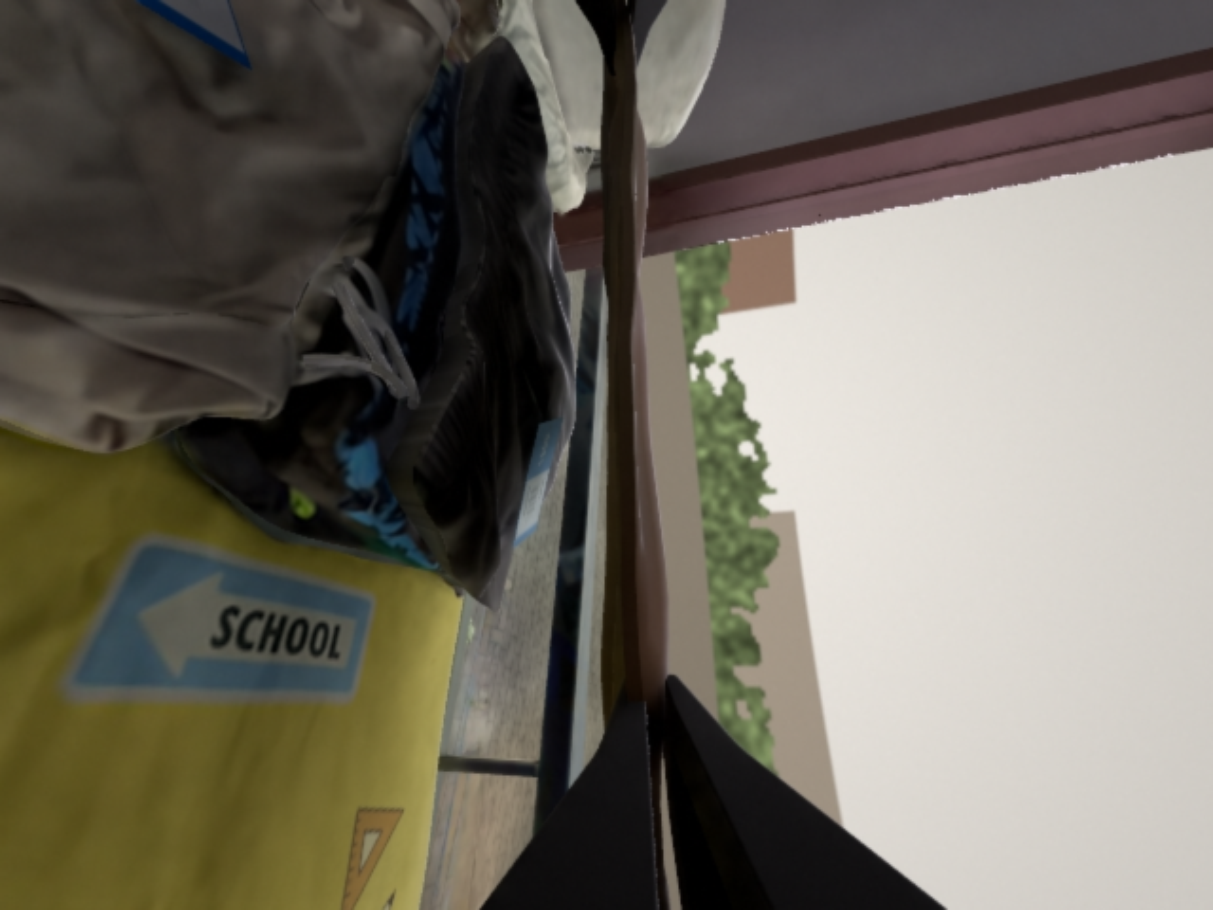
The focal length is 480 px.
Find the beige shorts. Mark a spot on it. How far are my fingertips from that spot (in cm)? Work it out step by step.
Where the fingertips would meet: at (650, 697), depth ≈ 10.8 cm
Beige shorts: at (179, 372), depth ≈ 16.6 cm
Ahead = object depth - fingertip depth = 16.6 - 10.8 = 5.8 cm
Right of the fingertips ≈ -15.8 cm
Down from the fingertips ≈ -8.4 cm
Total distance = √(ahead² + right² + down²) = √(5.8² + (-15.8)² + (-8.4)²) = 18.8 cm
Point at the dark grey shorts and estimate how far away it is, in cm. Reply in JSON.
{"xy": [461, 463], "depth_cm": 21.3}
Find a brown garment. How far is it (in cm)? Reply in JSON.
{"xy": [628, 550], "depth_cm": 9.6}
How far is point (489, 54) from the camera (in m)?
0.312
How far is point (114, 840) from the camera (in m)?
0.172
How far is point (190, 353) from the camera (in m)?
0.168
